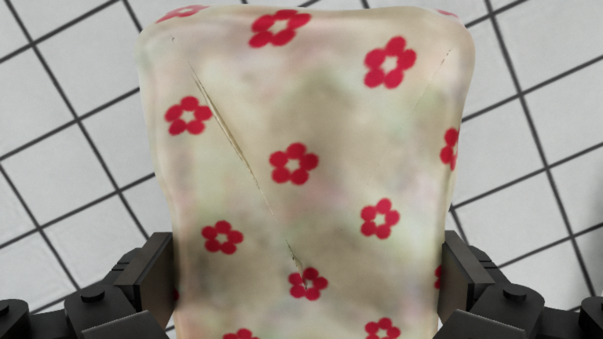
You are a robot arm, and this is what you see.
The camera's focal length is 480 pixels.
the red flowered package at (326, 219) camera range - 134 mm
point-to-point distance pixel (248, 202)–the red flowered package at (326, 219) - 22 mm
estimated depth of pixel (67, 300) - 106 mm
pixel (188, 297) depth - 142 mm
estimated depth of pixel (190, 175) - 135 mm
pixel (248, 202) depth from viewpoint - 134 mm
depth of pixel (501, 338) - 82 mm
Euclidean pixel (199, 270)–pixel (501, 338) - 87 mm
